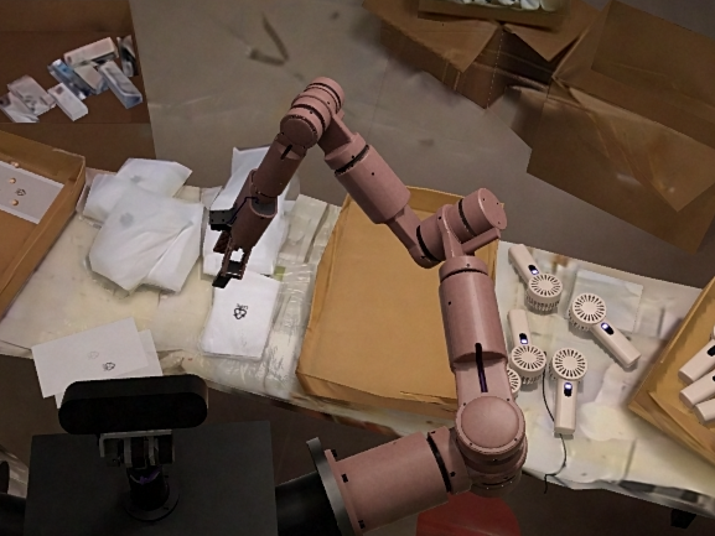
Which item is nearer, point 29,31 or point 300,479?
point 300,479

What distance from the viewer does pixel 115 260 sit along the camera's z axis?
6.062ft

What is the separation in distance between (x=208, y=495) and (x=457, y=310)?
1.294 ft

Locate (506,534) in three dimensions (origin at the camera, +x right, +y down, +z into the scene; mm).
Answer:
(298, 538, 2119)

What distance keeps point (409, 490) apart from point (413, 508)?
0.087 ft

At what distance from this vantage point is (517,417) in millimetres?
1259

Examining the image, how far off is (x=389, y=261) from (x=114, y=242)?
0.516 meters

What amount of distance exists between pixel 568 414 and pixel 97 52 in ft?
5.649

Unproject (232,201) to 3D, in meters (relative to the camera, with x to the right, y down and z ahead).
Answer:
(-0.240, -0.129, 1.944)

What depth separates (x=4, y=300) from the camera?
180.7 centimetres

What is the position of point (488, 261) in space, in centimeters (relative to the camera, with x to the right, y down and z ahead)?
(24.4, -1.2, 193.6)

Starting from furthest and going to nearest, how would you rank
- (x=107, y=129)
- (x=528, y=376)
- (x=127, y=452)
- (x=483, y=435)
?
(x=107, y=129) → (x=528, y=376) → (x=483, y=435) → (x=127, y=452)

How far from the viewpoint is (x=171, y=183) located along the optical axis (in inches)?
78.27

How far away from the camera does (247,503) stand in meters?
1.184

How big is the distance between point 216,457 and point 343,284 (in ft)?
2.344

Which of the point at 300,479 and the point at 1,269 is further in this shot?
the point at 1,269

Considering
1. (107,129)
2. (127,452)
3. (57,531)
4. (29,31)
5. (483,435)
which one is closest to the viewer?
(127,452)

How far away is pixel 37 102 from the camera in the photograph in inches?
105.22

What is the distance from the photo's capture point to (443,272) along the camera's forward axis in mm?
1379

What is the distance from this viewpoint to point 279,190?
1.418m

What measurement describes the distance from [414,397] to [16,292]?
29.69 inches

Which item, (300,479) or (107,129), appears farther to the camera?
(107,129)

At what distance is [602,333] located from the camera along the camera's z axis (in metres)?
1.820
